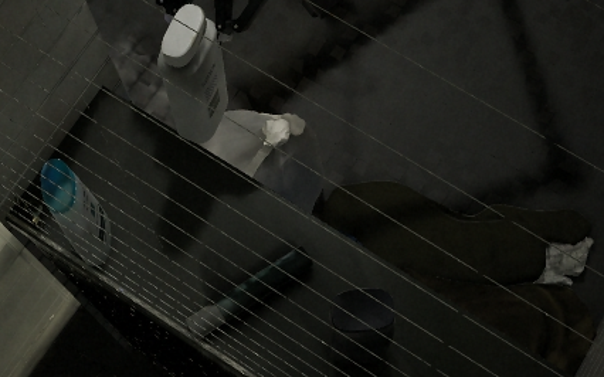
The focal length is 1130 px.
Prompt: Looking at this photo, what's the depth of point (329, 61)?
Response: 2.49 meters

Prompt: Give the depth of point (19, 109) relative to the camera.
Response: 1.32 meters

Prompt: Find the distance between point (596, 278) and the camera.
Response: 2.32 meters

Prompt: How far is point (333, 190) from where the picture was taken?
Response: 2.38 meters

Prompt: For this image, determine the depth of point (522, 245).
Response: 2.25 meters

